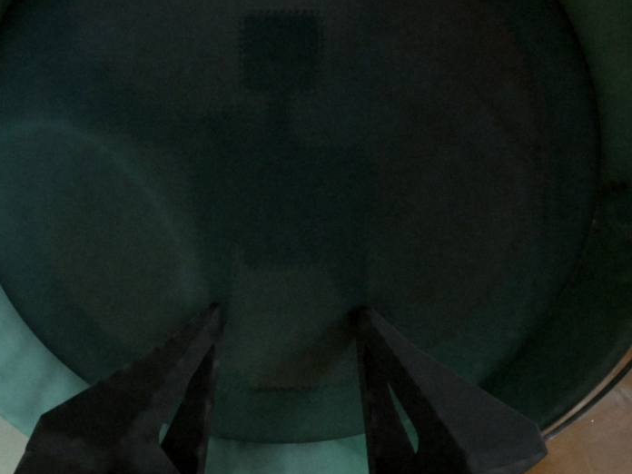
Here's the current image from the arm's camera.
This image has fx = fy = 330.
nearer of pixel (390, 54) and pixel (88, 314): Pixel (390, 54)
nearer of pixel (586, 191) and pixel (558, 331): Pixel (586, 191)
pixel (622, 338) depth estimate: 89 mm
depth reading for pixel (290, 100): 77 mm
estimated depth of pixel (367, 439): 93 mm
